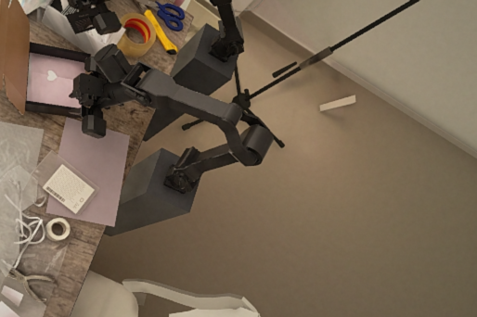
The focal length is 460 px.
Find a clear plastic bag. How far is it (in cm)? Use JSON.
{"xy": [56, 175], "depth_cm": 113.0}
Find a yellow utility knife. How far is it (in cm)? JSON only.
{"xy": [159, 31], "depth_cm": 135.4}
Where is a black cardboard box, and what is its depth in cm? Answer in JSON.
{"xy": [18, 35], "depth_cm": 104.7}
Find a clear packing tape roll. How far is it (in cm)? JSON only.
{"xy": [148, 35], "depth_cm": 131.5}
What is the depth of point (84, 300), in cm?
137.4
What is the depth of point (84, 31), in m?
1.163
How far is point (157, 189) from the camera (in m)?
1.255
